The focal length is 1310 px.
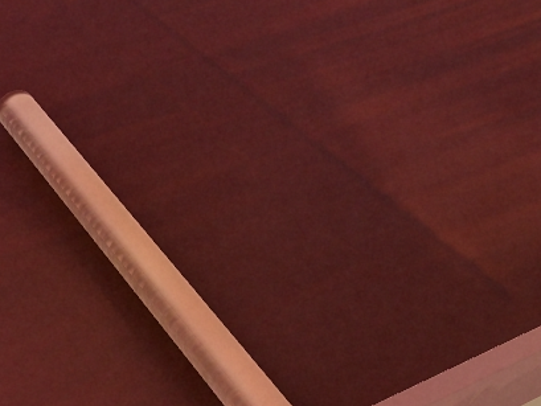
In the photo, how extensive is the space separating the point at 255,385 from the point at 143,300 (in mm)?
58

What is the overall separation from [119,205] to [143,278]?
0.04 metres

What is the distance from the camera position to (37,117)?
486 mm

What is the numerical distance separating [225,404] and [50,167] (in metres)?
0.12

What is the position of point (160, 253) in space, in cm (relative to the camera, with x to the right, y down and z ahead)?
(-3.6, 1.7, 43.1)

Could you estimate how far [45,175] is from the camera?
0.47 m

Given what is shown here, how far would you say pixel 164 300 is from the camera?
41.4cm

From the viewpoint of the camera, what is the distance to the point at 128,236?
1.427ft

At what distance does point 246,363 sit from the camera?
392 mm

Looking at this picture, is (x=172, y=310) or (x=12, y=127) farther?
(x=12, y=127)

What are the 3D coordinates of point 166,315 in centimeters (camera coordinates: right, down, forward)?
(-3.3, 3.5, 41.2)

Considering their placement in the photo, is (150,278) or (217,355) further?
(150,278)

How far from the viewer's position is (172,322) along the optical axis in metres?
0.41

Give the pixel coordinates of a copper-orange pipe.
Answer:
(191,329)

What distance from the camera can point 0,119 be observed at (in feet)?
1.63

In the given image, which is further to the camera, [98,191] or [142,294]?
[98,191]

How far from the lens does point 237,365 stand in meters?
0.39

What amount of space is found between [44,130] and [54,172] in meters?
0.02
